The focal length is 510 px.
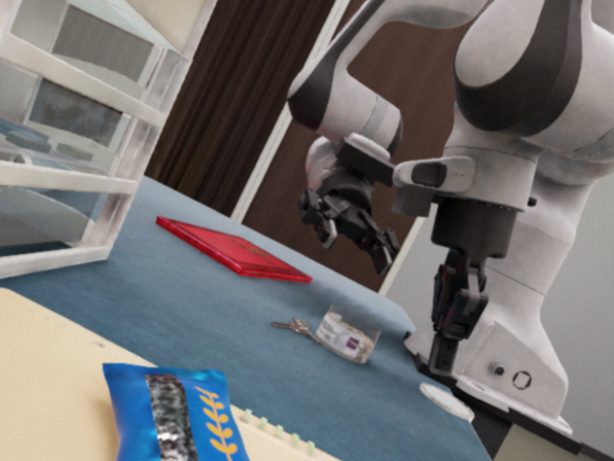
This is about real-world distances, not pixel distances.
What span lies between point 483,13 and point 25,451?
1.262 feet

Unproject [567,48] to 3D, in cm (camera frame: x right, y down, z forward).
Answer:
(16.9, -11.8, 33.6)

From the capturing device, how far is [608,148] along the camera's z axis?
1.356ft

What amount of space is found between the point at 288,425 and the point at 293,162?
4.346 ft

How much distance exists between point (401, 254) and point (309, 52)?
68.3cm

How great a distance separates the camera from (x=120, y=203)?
1.433 ft

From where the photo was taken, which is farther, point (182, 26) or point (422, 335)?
point (422, 335)

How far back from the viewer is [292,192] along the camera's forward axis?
159.8 centimetres

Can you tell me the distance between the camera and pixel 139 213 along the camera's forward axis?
0.714m

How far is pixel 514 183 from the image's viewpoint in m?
0.470

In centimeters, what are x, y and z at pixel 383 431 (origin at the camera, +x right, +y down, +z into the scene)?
(5.5, 14.4, 36.8)

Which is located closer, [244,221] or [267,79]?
[267,79]

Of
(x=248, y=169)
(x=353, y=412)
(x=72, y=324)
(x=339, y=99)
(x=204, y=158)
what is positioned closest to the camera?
(x=72, y=324)

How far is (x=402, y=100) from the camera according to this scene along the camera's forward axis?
5.234 ft

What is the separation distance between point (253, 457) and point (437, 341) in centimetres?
31.7

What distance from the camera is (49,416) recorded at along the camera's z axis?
0.641ft

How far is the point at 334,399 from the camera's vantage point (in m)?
0.383
